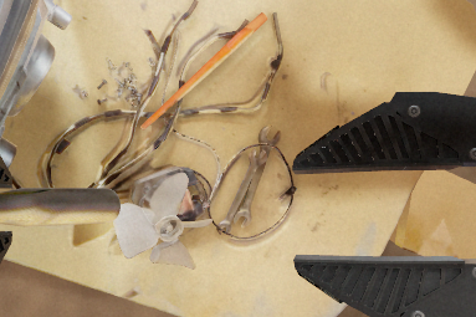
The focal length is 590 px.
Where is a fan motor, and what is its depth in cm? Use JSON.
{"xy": [139, 233], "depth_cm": 58.1}
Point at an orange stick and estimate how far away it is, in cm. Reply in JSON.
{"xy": [239, 40], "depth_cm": 61.1}
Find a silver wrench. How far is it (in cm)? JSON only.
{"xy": [252, 189], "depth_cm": 69.1}
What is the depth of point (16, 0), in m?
0.250
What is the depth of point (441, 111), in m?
0.227
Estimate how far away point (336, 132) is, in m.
0.235
